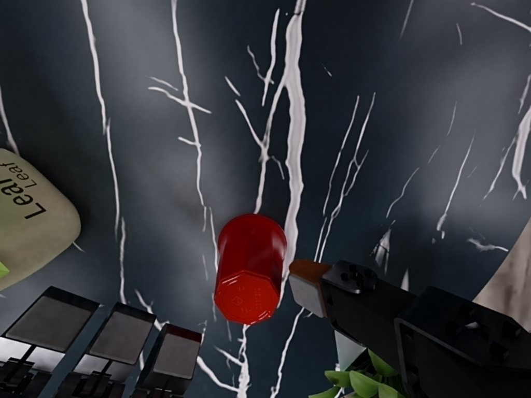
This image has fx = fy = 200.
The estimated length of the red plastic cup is 9.5 centimeters.
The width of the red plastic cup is 5.5 centimeters.
